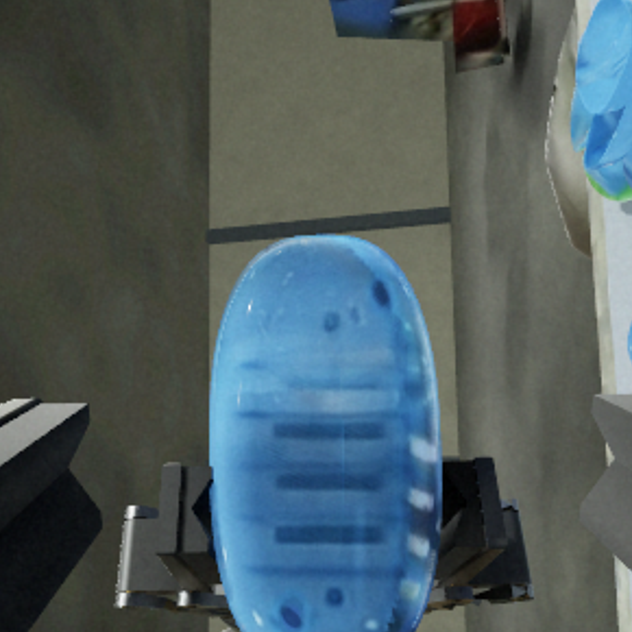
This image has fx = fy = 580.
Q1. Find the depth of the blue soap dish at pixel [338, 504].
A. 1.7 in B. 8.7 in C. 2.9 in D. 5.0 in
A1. D

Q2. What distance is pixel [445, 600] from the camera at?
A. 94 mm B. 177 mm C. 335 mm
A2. B

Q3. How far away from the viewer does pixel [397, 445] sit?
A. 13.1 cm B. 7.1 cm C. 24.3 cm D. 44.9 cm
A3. A

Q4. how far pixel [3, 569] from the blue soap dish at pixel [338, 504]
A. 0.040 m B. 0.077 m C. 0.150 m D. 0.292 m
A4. B

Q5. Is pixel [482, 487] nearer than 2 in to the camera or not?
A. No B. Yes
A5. A

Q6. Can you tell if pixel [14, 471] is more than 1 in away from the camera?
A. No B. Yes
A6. B

